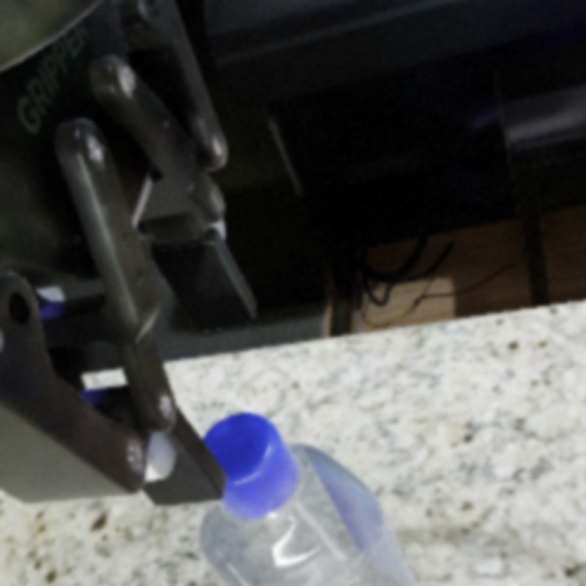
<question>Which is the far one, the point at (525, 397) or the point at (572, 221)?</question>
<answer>Measured from the camera, the farther of the point at (525, 397) and the point at (572, 221) is the point at (572, 221).</answer>
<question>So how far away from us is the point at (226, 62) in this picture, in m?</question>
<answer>The range from the camera to the point at (226, 62) is 1.34 m.</answer>
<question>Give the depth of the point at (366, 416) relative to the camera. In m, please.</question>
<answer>The point at (366, 416) lies at roughly 0.47 m from the camera.</answer>
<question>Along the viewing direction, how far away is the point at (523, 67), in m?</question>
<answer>The estimated depth of the point at (523, 67) from the camera is 1.45 m.</answer>
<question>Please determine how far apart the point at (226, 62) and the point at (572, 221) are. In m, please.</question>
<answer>As the crow flies, the point at (226, 62) to the point at (572, 221) is 0.94 m.</answer>
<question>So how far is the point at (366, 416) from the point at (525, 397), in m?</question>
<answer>The straight-line distance between the point at (366, 416) and the point at (525, 397) is 0.09 m.</answer>
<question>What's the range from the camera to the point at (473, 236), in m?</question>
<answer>The camera sees the point at (473, 236) at a depth of 1.90 m.</answer>
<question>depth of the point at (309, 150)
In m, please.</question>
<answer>The point at (309, 150) sits 1.66 m from the camera.</answer>
